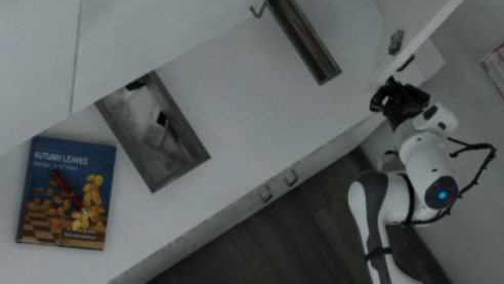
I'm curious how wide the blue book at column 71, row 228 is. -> 0.6 ft.
